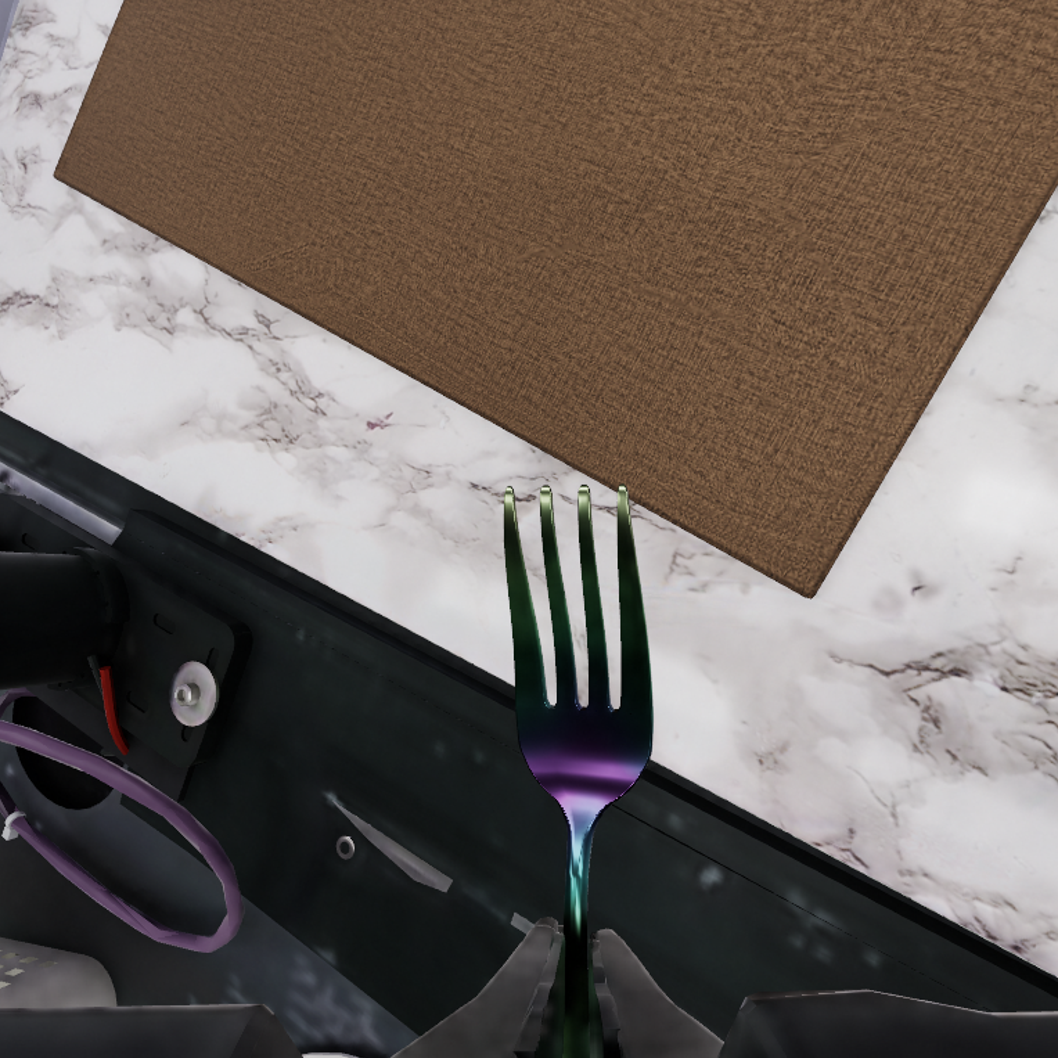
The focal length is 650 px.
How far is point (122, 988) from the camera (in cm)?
31.7
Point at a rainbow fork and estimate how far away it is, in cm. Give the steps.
Position in the image: (574, 734)
Endpoints: (533, 775), (646, 768)
Size in pixels = √((646 - 533)² + (775 - 768)²) = 113 px
True size ≈ 2.1 cm
Depth = focal length · true size / size in pixels = 650 · 2.1 / 113 = 12.1 cm
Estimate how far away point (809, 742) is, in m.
0.215
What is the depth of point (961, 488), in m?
0.205
